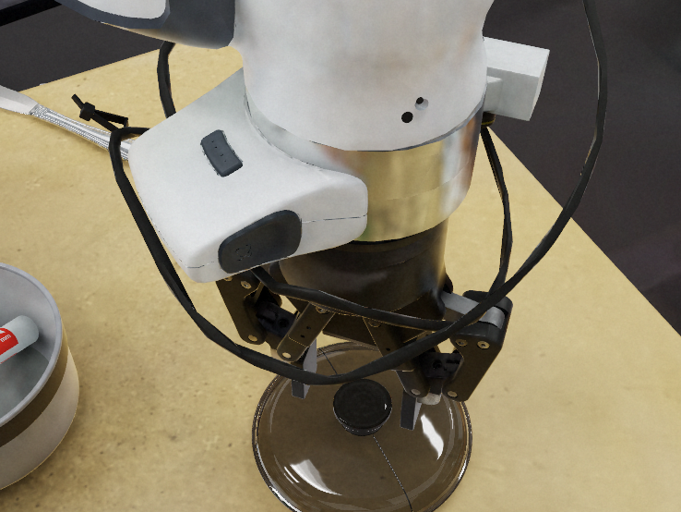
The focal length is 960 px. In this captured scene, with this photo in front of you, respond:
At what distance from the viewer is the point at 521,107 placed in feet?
1.373

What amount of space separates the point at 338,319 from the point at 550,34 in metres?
1.669

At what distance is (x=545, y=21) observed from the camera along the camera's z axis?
6.617ft

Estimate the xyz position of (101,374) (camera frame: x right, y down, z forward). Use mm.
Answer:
(-141, 70, 570)

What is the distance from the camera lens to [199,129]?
0.354 m

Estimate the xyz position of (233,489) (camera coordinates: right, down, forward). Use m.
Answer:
(-0.058, 0.126, 0.519)

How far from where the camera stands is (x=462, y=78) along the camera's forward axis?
0.322 metres

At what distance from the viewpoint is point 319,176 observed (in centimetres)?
33.0

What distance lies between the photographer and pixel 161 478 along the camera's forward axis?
524mm

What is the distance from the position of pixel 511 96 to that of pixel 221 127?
0.136 meters

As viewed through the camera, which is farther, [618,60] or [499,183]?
[618,60]

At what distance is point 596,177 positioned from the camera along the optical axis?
67.34 inches

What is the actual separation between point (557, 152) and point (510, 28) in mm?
378

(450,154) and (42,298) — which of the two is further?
(42,298)

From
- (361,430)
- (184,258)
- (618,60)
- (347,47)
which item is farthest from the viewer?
(618,60)

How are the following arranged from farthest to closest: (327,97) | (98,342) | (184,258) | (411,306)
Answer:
(98,342) > (411,306) > (184,258) > (327,97)

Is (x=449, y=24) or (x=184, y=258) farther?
(x=184, y=258)

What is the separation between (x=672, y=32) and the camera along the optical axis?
198.7 centimetres

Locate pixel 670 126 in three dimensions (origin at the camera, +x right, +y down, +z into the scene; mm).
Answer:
(616, -242, 1799)

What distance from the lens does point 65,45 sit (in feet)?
6.495

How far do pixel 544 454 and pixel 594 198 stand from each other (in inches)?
47.66

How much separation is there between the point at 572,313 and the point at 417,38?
34.5cm

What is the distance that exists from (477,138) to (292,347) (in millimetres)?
169
